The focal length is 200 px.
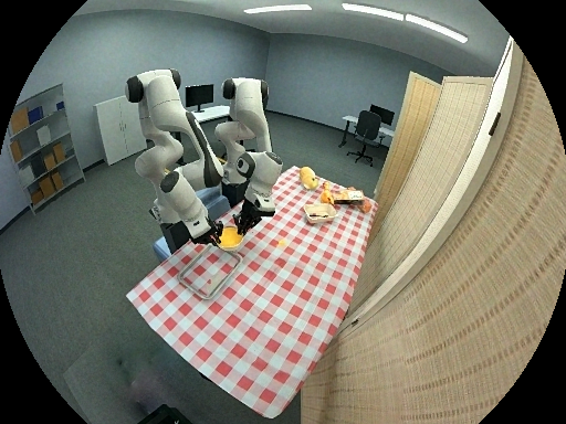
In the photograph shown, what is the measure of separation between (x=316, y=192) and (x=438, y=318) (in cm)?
109.4

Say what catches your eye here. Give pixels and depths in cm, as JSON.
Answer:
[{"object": "cookie box", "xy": [356, 194], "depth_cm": 117.5}, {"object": "beige rectangular container", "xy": [325, 207], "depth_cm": 112.1}, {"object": "yellow plush toy", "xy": [313, 181], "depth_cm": 124.6}, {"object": "rectangular tray", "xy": [216, 278], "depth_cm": 71.8}]

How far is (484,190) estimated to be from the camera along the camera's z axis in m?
0.194

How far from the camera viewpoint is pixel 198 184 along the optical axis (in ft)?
1.868

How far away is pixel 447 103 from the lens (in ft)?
2.036

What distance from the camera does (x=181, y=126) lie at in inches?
19.64

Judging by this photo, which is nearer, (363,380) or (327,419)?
(363,380)

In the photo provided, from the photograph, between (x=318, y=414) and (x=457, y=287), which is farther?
(x=318, y=414)

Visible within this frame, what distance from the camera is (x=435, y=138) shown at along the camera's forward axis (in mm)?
744

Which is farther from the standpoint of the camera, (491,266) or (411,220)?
(411,220)

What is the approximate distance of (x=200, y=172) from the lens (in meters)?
0.551

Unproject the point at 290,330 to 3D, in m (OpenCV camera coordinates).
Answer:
(0.025, 0.409, 0.600)

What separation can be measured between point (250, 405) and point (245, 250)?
62.3cm

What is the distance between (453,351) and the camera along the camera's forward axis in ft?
0.591

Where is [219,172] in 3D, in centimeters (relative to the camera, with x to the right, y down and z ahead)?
(-19.4, -11.9, 57.6)

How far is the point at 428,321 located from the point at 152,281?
888mm

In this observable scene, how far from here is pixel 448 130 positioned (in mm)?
619

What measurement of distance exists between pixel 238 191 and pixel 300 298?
805 millimetres
